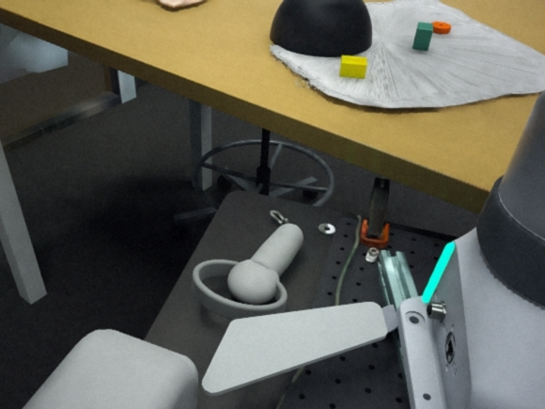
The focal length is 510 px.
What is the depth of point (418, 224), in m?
2.106
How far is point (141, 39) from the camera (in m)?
0.831
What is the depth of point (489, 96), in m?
0.693
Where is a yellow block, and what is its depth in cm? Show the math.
Location: (352, 70)
Opposite edges: (340, 65), (366, 68)
Size in pixels = √((366 − 340)² + (68 − 65)²) = 26 px
True size ≈ 3.6 cm
Distance = focal length × true size ÷ size in pixels = 510 × 3.6 ÷ 26 = 70.6 cm
